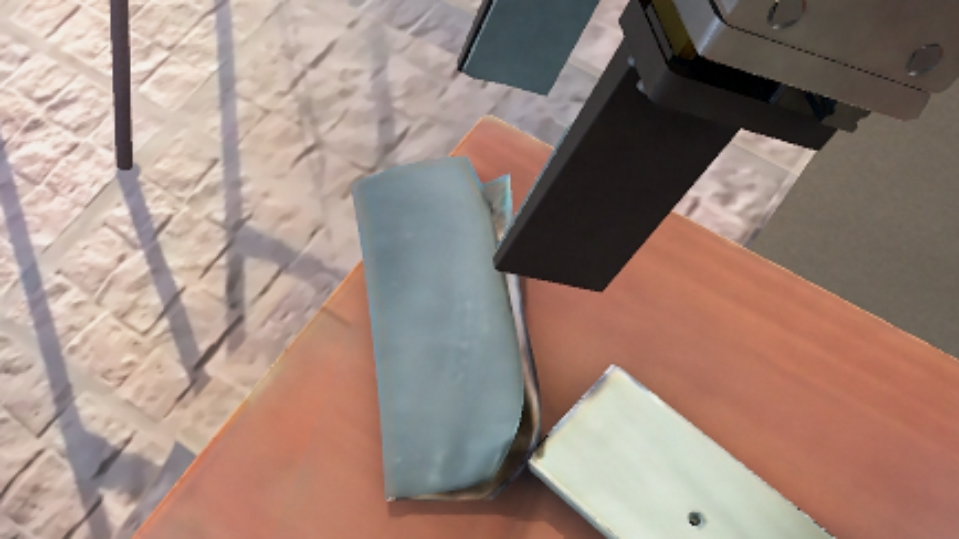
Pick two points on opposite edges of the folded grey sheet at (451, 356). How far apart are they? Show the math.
True size ≈ 13.0 cm
Endpoints: (430, 159), (468, 501)
Apparent size = sqrt((468 - 430)^2 + (501 - 159)^2) = 344 px
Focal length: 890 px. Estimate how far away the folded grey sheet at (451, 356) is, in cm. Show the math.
Depth = focal length * true size / apparent size = 890 * 13.0 / 344 = 33.6 cm
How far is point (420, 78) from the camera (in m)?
1.333
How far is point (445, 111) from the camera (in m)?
1.307
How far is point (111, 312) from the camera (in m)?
1.217
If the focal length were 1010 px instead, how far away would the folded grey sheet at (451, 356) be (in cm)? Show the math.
Depth = focal length * true size / apparent size = 1010 * 13.0 / 344 = 38.2 cm
